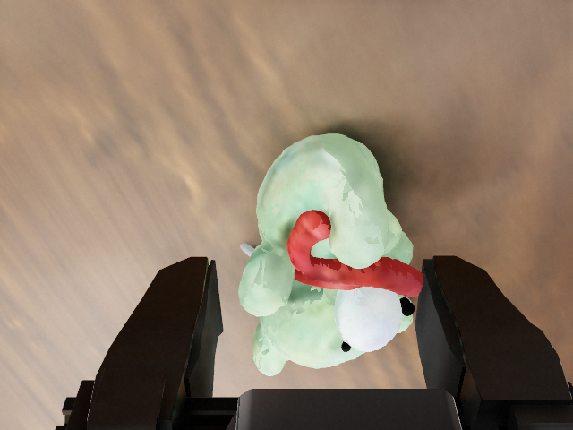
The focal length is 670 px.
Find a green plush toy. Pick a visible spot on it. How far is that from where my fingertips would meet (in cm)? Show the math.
Where the fingertips would meet: pixel (316, 294), depth ≈ 16.1 cm
Green plush toy: pixel (346, 245), depth ≈ 13.3 cm
Ahead = object depth - fingertip depth = 13.3 - 16.1 = -2.8 cm
Right of the fingertips ≈ 0.5 cm
Down from the fingertips ≈ -1.3 cm
Distance = √(ahead² + right² + down²) = √((-2.8)² + 0.5² + (-1.3)²) = 3.1 cm
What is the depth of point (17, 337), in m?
0.20
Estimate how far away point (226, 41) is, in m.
0.15
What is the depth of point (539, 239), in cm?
17.9
